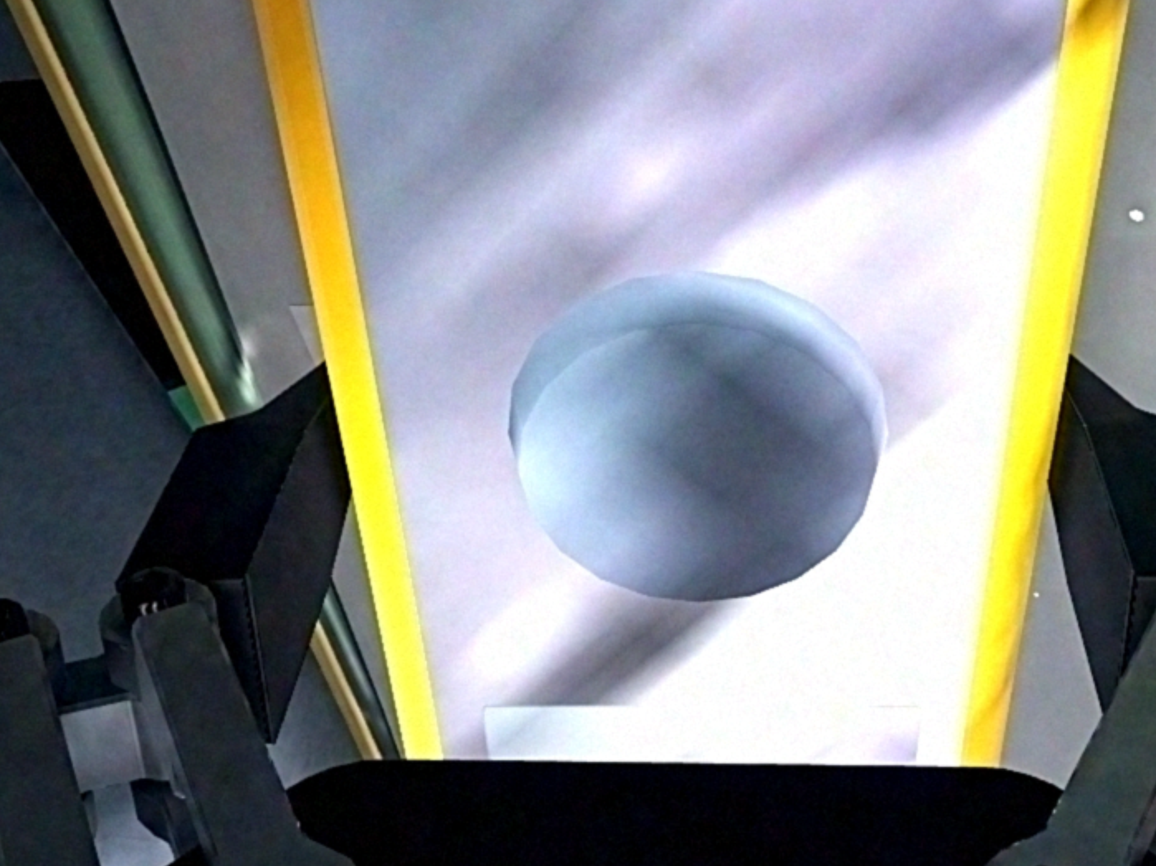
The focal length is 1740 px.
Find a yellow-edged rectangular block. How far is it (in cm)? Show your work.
Pixel: (708, 336)
Opposite edges: (297, 224), (1089, 233)
Apparent span = √((1089 - 297)² + (233 - 224)²) = 792 px
True span ≈ 7.8 cm
Distance = focal length · true span / apparent span = 1740 · 7.8 / 792 = 17.1 cm
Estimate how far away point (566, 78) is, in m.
0.156
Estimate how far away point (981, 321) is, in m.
0.176
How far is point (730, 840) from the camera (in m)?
0.130
